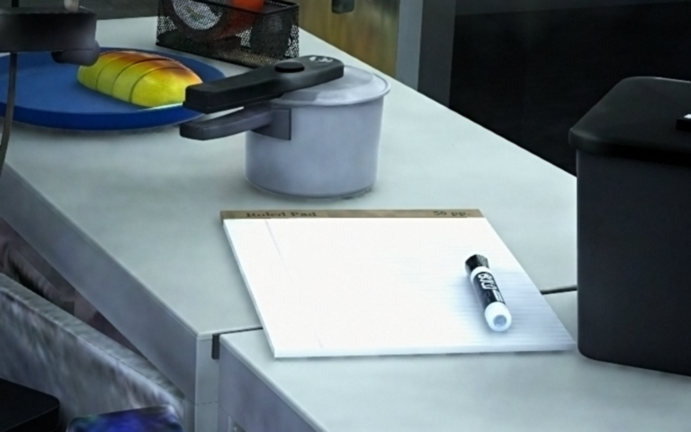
less depth (the black wire mesh holder at x=264, y=14 vs the pot lid at x=294, y=80):
pot lid
farther from camera (the spot at pixel x=262, y=76 vs the marker at x=490, y=302):
spot at pixel x=262, y=76
closer: the light grey pot at x=297, y=137 or the bin lid at x=655, y=128:
bin lid
